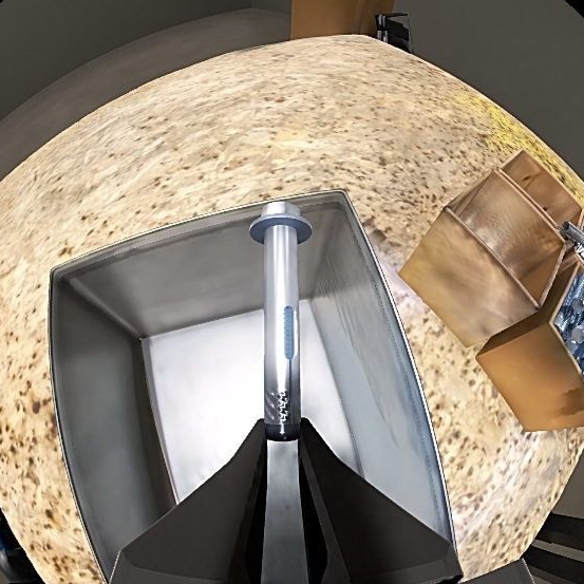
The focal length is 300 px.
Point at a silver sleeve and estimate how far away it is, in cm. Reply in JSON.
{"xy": [280, 287], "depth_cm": 10.0}
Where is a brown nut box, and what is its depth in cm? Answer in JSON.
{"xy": [551, 205], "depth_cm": 25.0}
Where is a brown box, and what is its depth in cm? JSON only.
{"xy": [504, 281], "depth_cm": 18.1}
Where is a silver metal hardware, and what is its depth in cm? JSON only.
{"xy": [288, 219], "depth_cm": 10.0}
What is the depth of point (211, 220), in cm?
15.3
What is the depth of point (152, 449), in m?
0.22
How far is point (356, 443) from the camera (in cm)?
23.4
